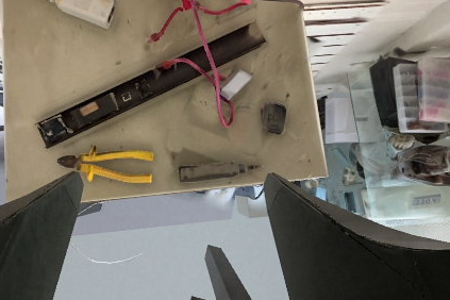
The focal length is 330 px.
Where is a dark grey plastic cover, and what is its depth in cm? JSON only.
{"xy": [270, 117], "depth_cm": 57.0}
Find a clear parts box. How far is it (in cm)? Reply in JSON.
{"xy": [428, 94], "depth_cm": 103.4}
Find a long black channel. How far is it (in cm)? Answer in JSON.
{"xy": [153, 78], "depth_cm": 58.5}
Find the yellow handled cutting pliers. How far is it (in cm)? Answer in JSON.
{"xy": [110, 173], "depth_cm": 53.8}
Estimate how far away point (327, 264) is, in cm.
9.5
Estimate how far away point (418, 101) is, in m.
1.054
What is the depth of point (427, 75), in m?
1.044
